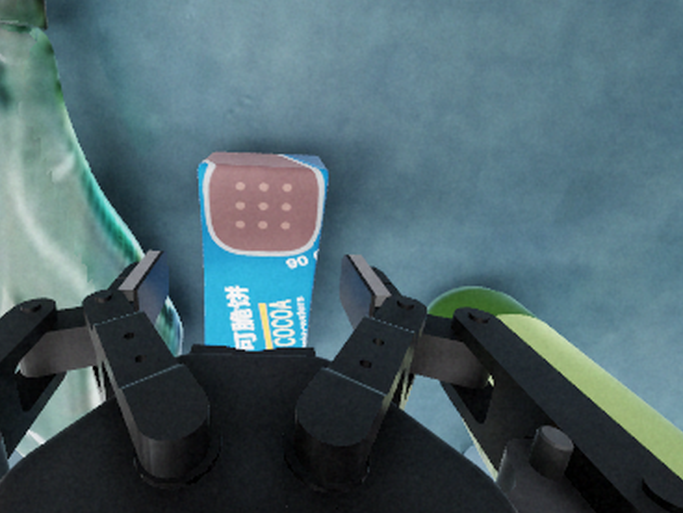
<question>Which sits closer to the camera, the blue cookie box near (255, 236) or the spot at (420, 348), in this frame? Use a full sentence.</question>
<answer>Of the two, the blue cookie box near (255, 236) and the spot at (420, 348), the one nearest the camera is the spot at (420, 348).</answer>
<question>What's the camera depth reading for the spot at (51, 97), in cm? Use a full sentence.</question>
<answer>The camera is separated from the spot at (51, 97) by 10.6 centimetres.</answer>
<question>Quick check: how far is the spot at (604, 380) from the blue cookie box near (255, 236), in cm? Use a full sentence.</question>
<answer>Going straight from the spot at (604, 380) to the blue cookie box near (255, 236) covers 14.3 centimetres.</answer>
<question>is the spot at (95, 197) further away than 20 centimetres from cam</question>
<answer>No.</answer>
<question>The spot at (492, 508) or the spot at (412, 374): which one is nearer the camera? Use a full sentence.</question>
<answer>Comparing how far the spot at (492, 508) and the spot at (412, 374) are from the camera, the nearer is the spot at (492, 508).</answer>
